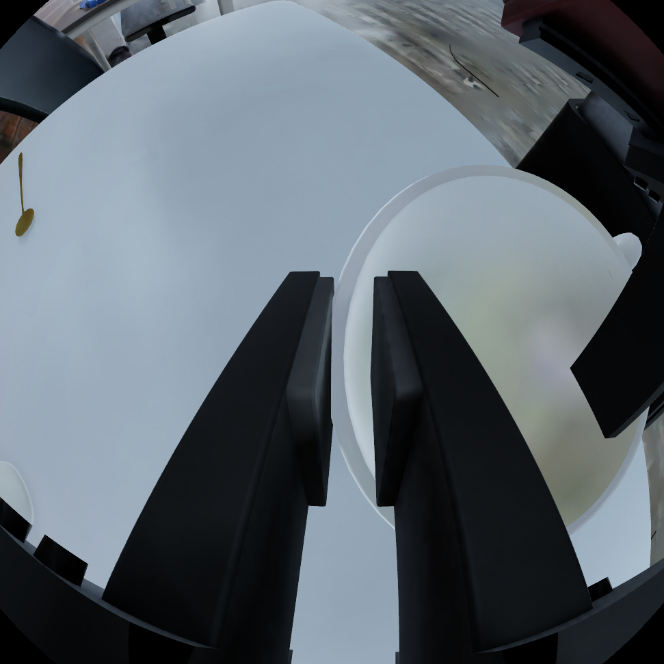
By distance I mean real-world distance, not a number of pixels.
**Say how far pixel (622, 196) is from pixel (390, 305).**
Roughly 0.273 m.

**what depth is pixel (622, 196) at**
Roughly 0.144 m.

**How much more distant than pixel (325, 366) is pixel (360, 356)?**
0.066 m, approximately.

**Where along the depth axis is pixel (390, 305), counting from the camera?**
About 0.048 m from the camera.

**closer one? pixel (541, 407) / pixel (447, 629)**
Pixel (447, 629), I think.

